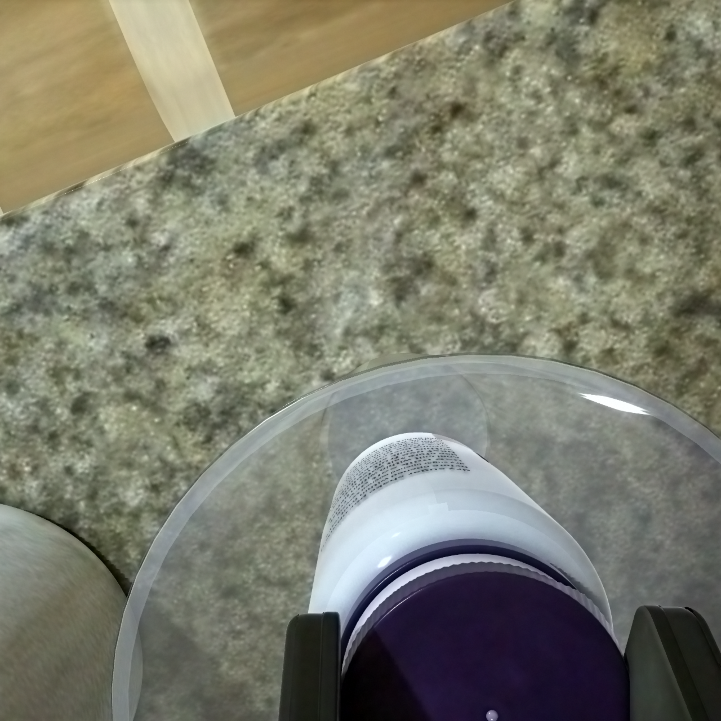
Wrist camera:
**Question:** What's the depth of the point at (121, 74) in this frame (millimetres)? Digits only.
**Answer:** 373

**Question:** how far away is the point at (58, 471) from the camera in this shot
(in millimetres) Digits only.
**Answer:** 303

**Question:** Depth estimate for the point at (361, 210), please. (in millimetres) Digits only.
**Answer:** 289

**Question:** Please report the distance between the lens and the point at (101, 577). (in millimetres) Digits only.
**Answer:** 296

